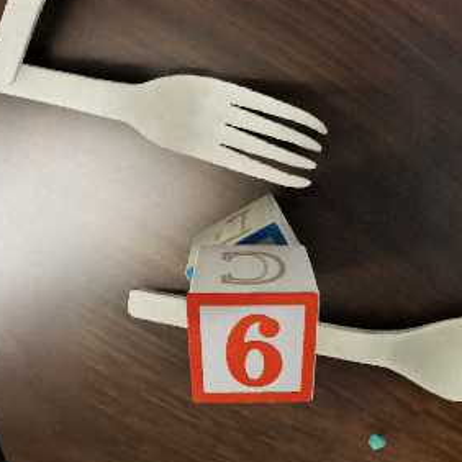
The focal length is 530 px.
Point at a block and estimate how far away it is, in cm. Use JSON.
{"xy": [272, 335], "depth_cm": 11.9}
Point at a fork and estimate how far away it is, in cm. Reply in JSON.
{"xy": [199, 105], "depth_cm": 15.2}
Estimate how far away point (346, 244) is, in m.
0.174
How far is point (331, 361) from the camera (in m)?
0.195
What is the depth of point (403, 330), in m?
0.181
